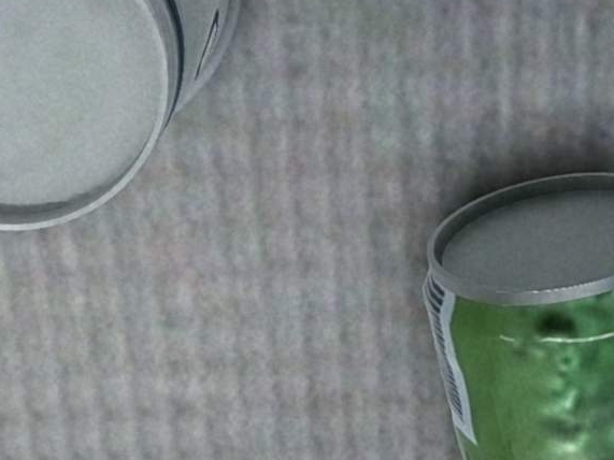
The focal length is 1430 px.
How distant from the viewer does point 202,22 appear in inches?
9.97

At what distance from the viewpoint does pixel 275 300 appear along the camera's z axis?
32.4cm

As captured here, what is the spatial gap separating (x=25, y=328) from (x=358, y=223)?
79mm

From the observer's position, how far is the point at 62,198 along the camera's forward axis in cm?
22.9

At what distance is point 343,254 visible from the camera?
32.1 centimetres

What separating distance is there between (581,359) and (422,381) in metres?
0.069

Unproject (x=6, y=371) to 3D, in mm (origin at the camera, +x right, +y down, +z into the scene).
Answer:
(-69, 33, 325)

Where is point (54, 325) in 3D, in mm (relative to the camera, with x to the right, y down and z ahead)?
(-57, 22, 322)

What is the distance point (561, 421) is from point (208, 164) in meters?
0.092

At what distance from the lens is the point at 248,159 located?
1.018ft

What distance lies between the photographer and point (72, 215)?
0.225 metres

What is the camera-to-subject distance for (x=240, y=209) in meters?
0.315

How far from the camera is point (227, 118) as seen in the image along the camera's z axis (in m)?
0.306

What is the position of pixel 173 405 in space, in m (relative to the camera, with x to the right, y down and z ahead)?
(-0.031, 0.041, 0.332)

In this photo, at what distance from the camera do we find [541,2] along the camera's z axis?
0.991 ft

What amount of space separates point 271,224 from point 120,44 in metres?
0.103
